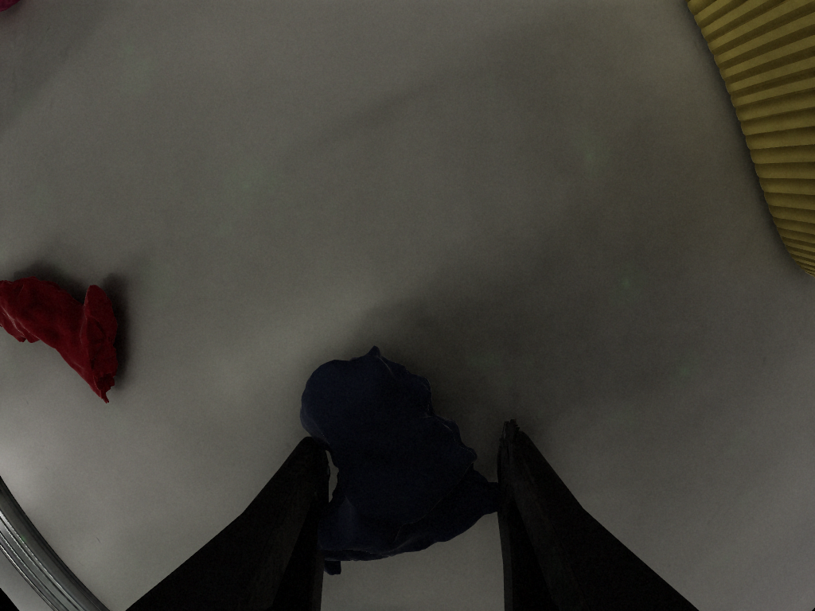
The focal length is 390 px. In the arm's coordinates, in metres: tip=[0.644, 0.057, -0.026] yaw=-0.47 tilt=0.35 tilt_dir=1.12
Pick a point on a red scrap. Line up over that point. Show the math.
Red scrap: pixel (94, 328)
Spot straight below the gripper: (410, 427)
Offset right in the picture ≈ -0.100 m
Offset up in the picture ≈ 0.032 m
Picture right, in the arm's axes = (cos(yaw), sin(yaw)) = (cos(-0.47), sin(-0.47)) = (0.892, -0.453)
Picture up, in the arm's axes = (-sin(yaw), cos(yaw)) = (0.453, 0.892)
Move = offset right × picture right + offset up × picture up = -0.100 × (0.892, -0.453) + 0.032 × (0.453, 0.892) = (-0.075, 0.074) m
Goal = tip + move = (0.644, 0.057) + (-0.075, 0.074) = (0.569, 0.131) m
Distance to move = √((-0.075)² + 0.074²) = 0.105 m
Already lined up (within 0.02 m)? 0.105 ≥ 0.02, so no
